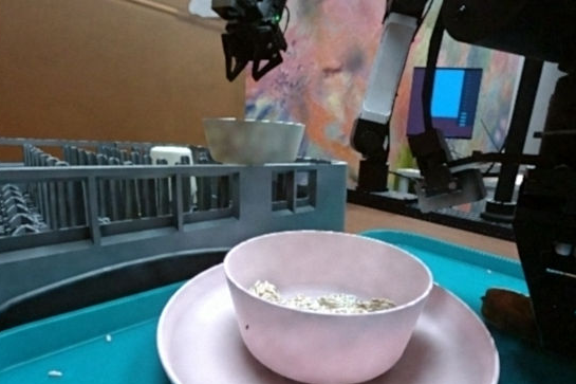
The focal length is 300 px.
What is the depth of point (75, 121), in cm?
72.2
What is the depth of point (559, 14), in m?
0.120
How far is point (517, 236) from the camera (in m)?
0.159
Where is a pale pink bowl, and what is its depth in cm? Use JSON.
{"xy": [277, 339], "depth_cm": 13.8}
